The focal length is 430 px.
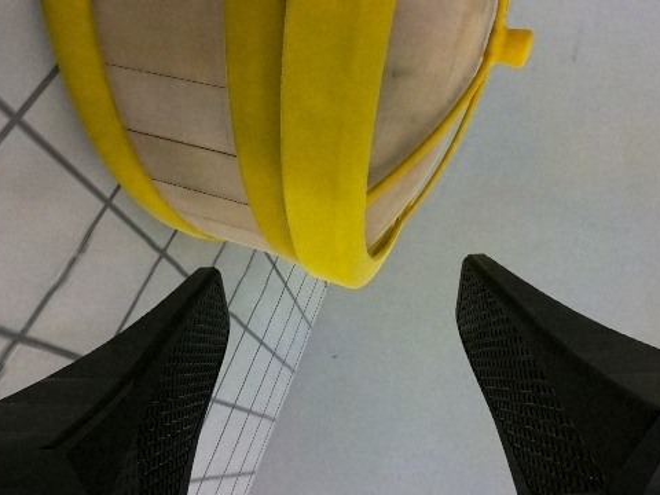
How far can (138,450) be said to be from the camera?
70mm

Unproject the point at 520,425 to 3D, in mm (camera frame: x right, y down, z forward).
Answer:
(39, 37, 87)

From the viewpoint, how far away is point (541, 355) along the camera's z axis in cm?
7.6

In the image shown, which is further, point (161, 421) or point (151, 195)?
point (151, 195)

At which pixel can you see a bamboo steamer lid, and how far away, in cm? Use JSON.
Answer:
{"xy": [377, 55], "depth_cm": 9.0}

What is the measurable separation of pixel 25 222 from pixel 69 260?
20 millimetres

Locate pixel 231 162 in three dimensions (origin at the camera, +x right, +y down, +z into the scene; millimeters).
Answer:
(-26, -23, 115)

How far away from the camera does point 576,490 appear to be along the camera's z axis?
6.7 cm

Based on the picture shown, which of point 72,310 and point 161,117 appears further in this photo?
point 72,310

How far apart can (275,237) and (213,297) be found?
35 mm

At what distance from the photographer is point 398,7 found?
0.328 feet

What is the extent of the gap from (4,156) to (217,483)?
11.08 inches

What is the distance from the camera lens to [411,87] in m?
0.118

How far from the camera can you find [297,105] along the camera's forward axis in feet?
0.306

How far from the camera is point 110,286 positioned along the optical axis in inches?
6.03

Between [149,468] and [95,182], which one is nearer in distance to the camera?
[149,468]

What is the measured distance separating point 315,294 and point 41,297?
0.311 m

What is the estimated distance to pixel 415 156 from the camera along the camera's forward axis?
132 millimetres
